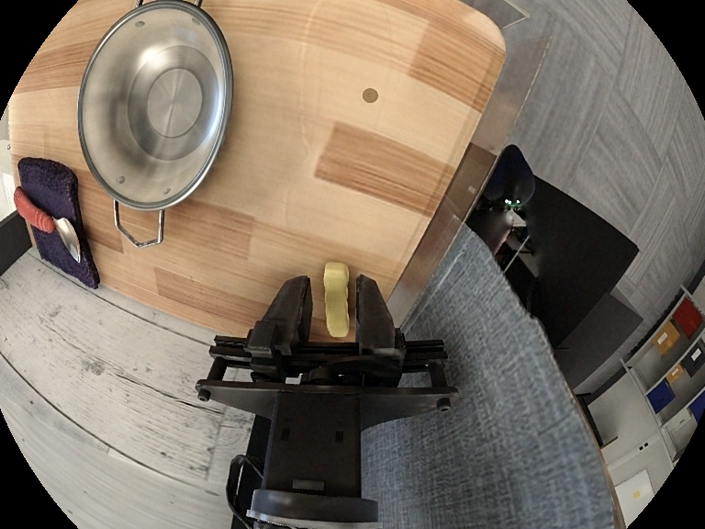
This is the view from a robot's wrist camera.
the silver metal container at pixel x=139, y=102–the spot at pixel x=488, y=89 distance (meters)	0.178
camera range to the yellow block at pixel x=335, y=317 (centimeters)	16.0
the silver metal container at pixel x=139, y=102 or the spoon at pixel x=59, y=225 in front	silver metal container
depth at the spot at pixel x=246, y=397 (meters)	0.082
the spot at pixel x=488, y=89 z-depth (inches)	3.7
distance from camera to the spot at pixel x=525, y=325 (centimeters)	8.0
